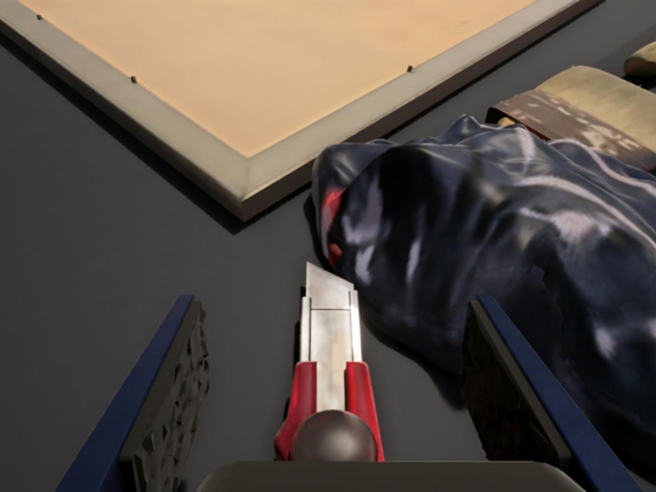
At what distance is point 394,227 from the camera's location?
0.177 m

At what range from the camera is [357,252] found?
0.186 m

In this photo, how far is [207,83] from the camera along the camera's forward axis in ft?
0.889

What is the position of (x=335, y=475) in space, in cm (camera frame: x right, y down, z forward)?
(0.0, 1.3, 3.0)

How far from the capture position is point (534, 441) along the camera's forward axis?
0.283ft

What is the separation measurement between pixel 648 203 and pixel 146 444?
0.179 m

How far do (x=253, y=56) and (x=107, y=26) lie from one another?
0.103 m

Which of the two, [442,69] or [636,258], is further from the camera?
[442,69]

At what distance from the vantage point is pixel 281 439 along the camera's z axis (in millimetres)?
138

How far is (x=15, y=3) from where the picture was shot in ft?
1.105

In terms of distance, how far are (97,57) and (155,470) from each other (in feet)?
0.879

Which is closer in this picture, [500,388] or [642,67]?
[500,388]

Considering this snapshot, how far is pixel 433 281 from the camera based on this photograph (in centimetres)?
16.7

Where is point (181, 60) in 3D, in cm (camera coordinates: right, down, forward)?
(-8.3, -10.5, 28.8)

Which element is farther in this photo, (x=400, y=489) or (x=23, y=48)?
(x=23, y=48)

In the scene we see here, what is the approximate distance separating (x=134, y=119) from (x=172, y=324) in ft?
0.545

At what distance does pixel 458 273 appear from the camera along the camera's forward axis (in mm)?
161
